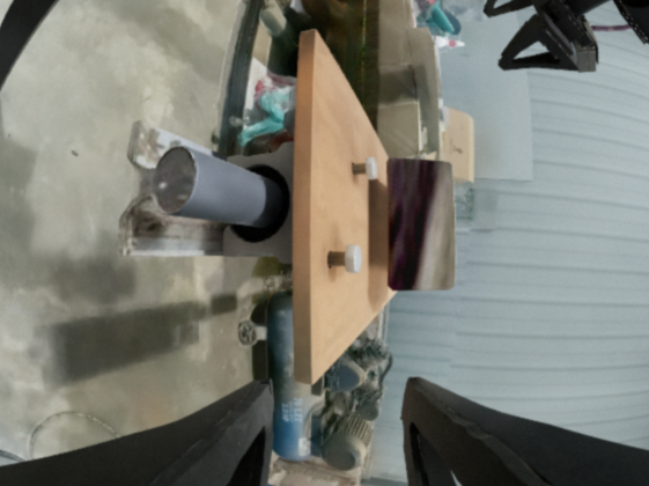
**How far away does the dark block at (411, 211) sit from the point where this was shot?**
Maybe 0.17 metres.

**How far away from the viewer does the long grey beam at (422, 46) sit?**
About 0.57 metres.

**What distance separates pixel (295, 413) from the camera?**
Approximately 1.30 metres.

